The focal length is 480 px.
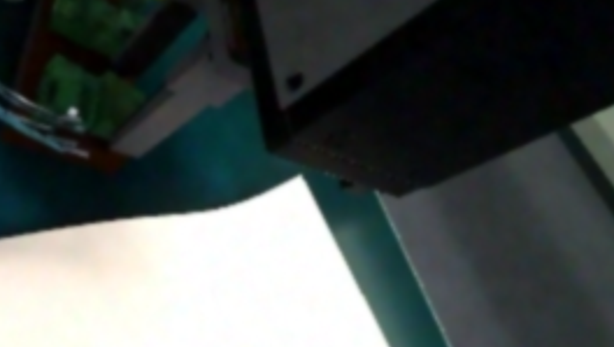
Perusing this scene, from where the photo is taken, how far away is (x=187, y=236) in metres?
0.213

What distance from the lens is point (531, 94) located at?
8.9cm

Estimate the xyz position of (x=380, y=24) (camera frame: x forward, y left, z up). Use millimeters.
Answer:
(77, -10, 24)

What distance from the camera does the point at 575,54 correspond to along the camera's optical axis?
8.1 centimetres

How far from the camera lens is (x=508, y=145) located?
10.4 centimetres

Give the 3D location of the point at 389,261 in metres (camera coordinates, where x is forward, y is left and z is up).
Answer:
(0.339, -0.044, -0.051)

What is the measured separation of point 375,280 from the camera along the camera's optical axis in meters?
0.318

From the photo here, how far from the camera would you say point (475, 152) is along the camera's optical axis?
0.105 m

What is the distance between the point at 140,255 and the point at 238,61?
0.106 metres

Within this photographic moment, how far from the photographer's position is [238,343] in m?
0.208

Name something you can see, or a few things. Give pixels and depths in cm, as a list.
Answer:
- green plug (82, 15): 18.7 cm

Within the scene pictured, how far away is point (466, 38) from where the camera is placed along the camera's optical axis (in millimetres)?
71
